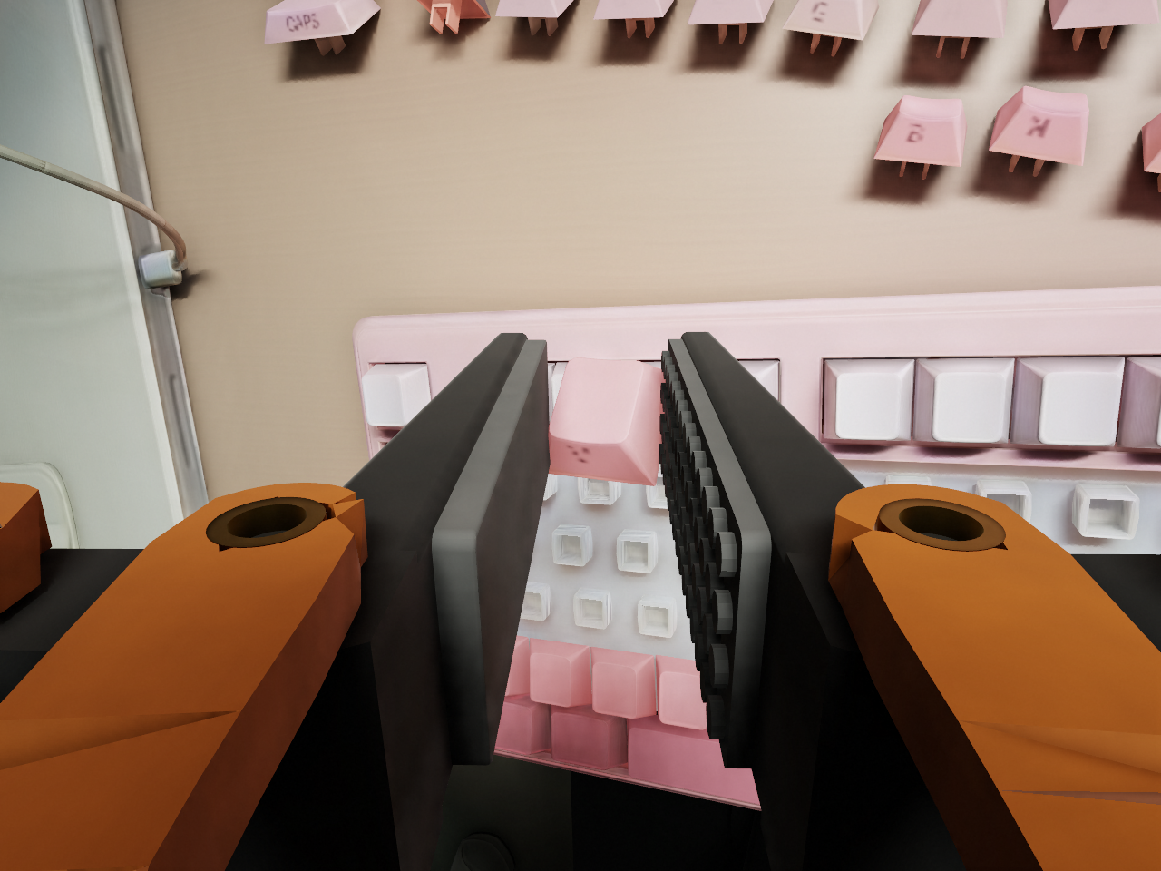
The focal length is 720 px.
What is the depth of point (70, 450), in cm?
28.1
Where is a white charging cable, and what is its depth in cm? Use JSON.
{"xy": [162, 268], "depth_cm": 25.5}
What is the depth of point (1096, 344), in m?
0.143
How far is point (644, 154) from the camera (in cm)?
19.9
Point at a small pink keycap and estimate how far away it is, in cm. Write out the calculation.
Pixel: (611, 693)
Edge pixels: (622, 650), (624, 717)
Size in pixels = √((624 - 622)² + (717 - 650)²) = 67 px
Real size ≈ 1.7 cm
Distance from the camera = focal length × real size / size in pixels = 720 × 1.7 / 67 = 18.3 cm
